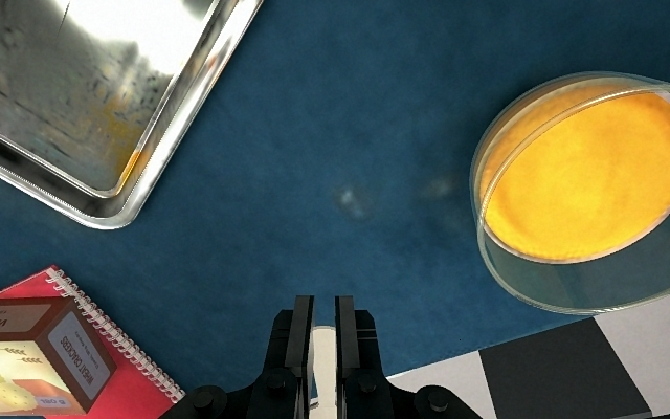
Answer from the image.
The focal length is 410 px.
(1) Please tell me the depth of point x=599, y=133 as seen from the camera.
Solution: 224 mm
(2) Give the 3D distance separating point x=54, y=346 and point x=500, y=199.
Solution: 355 mm
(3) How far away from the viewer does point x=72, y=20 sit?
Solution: 246 mm
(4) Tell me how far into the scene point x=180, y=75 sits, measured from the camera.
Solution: 258 mm
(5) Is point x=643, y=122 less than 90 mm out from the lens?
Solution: no
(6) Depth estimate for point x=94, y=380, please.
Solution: 371 mm
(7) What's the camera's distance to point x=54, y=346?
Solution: 332 mm
